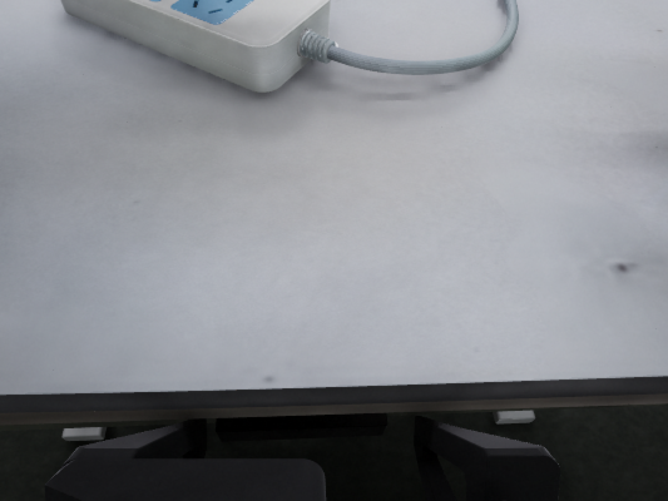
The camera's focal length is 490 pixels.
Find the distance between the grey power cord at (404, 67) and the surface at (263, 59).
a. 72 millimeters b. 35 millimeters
a. 72 millimeters
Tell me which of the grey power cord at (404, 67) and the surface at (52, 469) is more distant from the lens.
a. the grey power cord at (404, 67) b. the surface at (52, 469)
b. the surface at (52, 469)
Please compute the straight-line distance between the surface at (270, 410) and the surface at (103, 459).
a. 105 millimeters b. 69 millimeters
b. 69 millimeters
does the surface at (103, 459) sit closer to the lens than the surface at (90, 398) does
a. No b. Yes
b. Yes
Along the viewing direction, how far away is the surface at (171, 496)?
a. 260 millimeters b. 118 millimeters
b. 118 millimeters
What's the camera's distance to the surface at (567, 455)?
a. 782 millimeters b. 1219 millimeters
a. 782 millimeters
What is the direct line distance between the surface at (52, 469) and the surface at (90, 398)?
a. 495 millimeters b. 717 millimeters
b. 717 millimeters
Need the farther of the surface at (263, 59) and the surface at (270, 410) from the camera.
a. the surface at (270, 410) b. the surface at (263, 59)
b. the surface at (263, 59)
